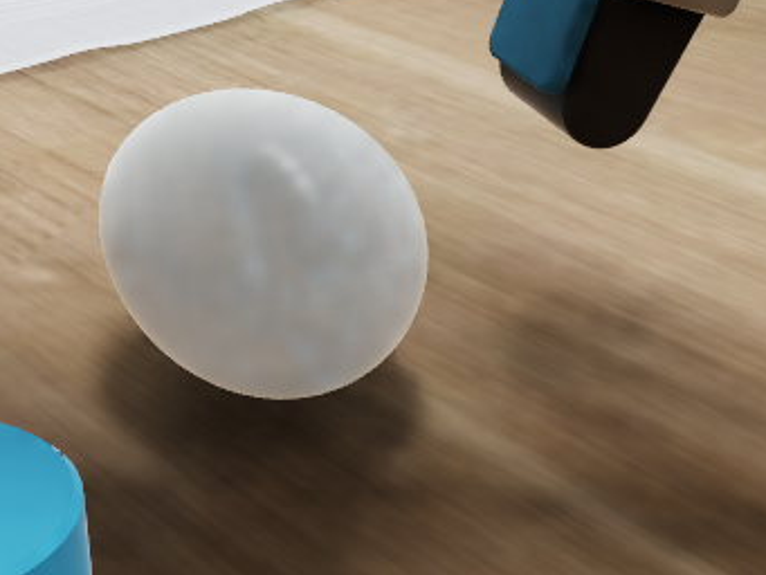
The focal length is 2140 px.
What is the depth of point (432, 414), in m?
0.328
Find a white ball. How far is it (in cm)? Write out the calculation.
Position in the image: (205, 239)
Edges: (101, 244), (426, 244)
Size in pixels = 426 − 101 = 325 px
Real size ≈ 5.0 cm
Distance = focal length × real size / size in pixels = 2140 × 5.0 / 325 = 32.9 cm
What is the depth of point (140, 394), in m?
0.343
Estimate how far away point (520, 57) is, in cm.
33.3
